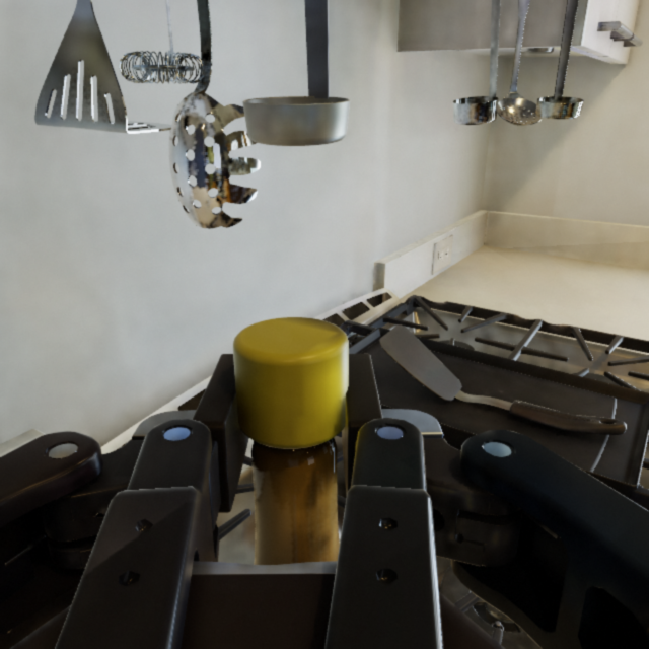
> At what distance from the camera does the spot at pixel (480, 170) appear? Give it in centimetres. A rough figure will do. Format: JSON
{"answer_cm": 163}
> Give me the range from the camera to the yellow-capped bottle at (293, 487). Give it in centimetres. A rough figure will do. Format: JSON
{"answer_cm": 12}
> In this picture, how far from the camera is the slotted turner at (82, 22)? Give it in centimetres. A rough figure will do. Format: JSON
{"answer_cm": 37}
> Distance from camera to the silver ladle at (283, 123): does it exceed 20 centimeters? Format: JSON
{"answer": true}
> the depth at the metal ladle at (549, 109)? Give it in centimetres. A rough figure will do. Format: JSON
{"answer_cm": 86}
